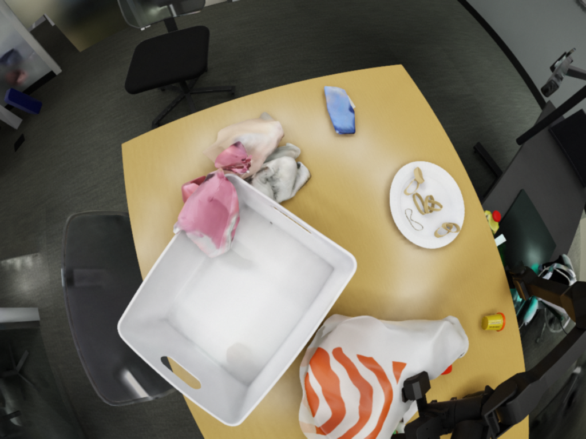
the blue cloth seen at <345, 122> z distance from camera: 651 millimetres
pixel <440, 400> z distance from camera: 511 millimetres
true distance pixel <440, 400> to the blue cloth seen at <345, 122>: 776 millimetres
